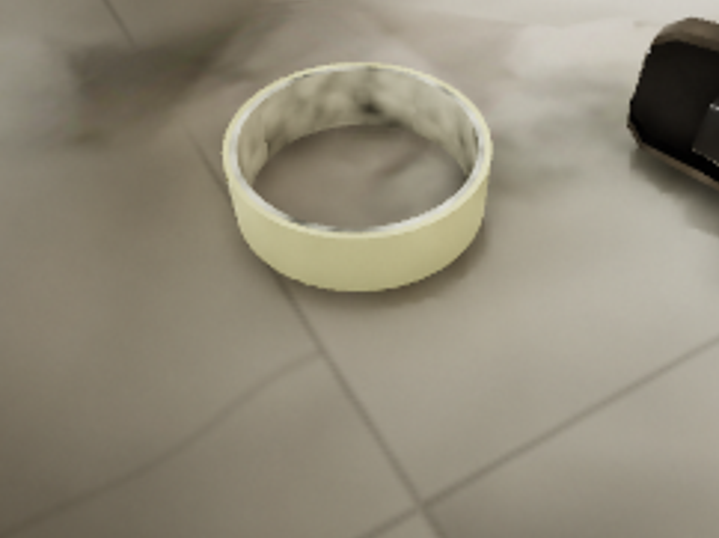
teleop here, will the cream tape roll fit between the pads at 200 mm open? Write 1 for yes and 0 for no.
Answer: 1
What's the z-distance of the cream tape roll from the camera?
Answer: roughly 244 mm
